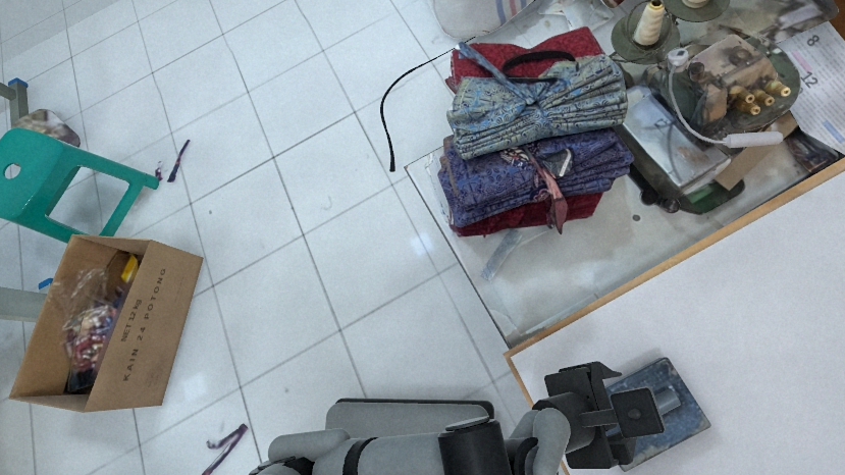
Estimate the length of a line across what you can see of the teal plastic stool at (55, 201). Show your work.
Actual size: about 32.8 cm
Opposite edges: (43, 234), (77, 146)
Size in pixels = sqrt((77 - 43)^2 + (234 - 146)^2) = 94 px
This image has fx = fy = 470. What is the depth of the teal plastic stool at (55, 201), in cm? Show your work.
Distance = focal length * actual size / size in pixels = 470 * 32.8 / 94 = 164.0 cm
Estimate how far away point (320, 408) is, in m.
1.532
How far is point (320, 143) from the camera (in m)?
1.936
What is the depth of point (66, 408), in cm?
135.4
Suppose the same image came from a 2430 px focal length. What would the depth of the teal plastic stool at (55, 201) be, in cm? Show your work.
Distance = focal length * actual size / size in pixels = 2430 * 32.8 / 94 = 847.9 cm
